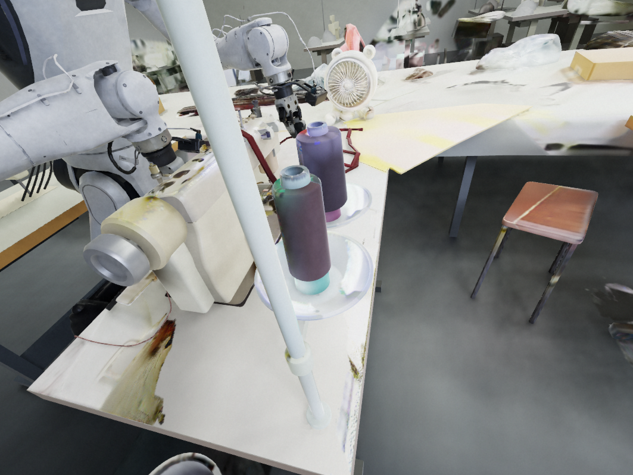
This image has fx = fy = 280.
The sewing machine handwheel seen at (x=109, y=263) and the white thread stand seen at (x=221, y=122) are 36 cm apart.
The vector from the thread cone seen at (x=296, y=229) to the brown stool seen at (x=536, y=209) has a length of 114 cm.
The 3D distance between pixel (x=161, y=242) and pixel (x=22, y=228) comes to 88 cm.
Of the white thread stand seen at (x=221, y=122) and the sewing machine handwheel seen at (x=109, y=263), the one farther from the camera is the sewing machine handwheel.
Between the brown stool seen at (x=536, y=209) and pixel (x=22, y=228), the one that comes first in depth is pixel (x=22, y=228).
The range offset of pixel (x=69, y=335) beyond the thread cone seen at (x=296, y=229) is 94 cm.
